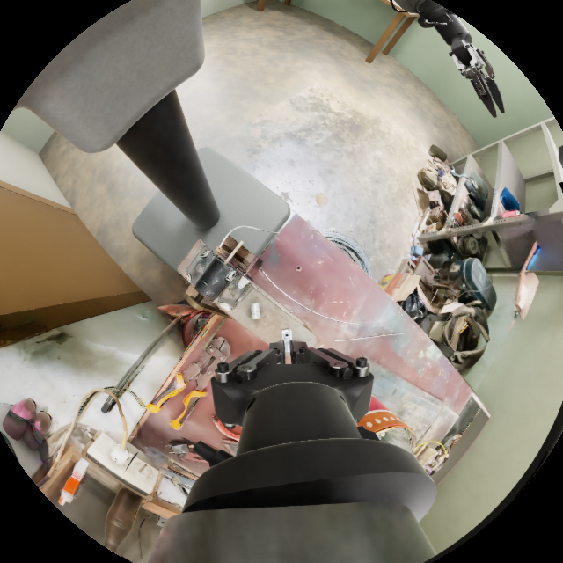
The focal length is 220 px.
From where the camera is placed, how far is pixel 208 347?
333mm

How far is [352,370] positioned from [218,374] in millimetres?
74

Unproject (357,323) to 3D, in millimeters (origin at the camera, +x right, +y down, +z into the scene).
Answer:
(140, 77, 384)

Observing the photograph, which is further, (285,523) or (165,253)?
(165,253)

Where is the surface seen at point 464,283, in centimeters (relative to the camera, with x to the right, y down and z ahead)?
(88.5, 1.1, 81.0)

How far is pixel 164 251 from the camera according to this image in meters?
0.881

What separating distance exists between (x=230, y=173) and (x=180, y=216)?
0.300m

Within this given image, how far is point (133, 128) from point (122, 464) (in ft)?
1.798

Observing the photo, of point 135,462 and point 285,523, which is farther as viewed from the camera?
point 135,462

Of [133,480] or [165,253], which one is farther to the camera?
[165,253]

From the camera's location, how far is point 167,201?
87.3 cm

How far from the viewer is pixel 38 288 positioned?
377mm

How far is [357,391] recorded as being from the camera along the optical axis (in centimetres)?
9.8

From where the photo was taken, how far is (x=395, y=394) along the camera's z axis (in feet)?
1.322

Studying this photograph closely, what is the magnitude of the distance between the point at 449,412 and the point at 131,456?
0.825 m

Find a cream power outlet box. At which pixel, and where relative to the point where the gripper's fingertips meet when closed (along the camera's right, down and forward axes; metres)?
[142,476], offset (-0.260, 0.294, 0.004)

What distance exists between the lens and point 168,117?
0.758ft

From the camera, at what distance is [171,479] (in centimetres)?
30.1
